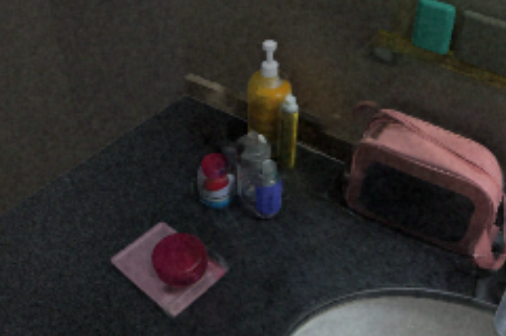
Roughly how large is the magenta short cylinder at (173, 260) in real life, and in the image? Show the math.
Physical span ≈ 7.2 cm
Endpoints: (151, 260), (207, 260)
Span in the image = 207 − 151 = 56 px
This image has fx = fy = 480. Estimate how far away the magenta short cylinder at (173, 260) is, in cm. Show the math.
Distance = focal length × physical span / span in the image = 480 × 7.2 / 56 = 61.7 cm
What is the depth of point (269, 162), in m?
0.646
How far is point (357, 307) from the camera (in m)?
0.609
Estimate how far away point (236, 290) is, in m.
0.585
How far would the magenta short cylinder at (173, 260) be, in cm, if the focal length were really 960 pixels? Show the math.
Distance = focal length × physical span / span in the image = 960 × 7.2 / 56 = 123.4 cm
